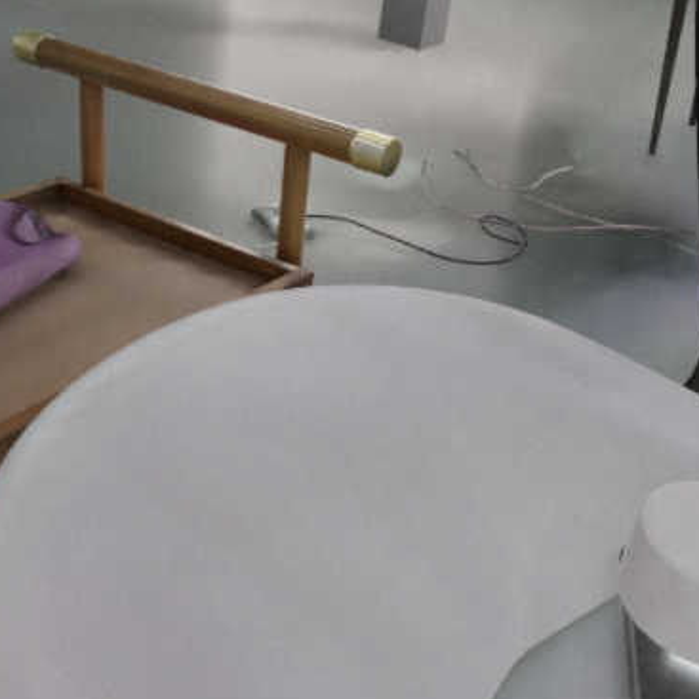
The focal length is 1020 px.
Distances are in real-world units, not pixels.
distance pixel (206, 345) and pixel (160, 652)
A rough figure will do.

About 22 centimeters.

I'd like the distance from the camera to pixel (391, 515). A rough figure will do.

Estimated at 49 centimeters.

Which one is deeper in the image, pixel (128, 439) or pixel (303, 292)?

It's pixel (303, 292).

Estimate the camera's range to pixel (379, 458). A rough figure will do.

About 52 centimeters.

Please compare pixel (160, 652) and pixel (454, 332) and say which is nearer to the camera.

Pixel (160, 652) is nearer.

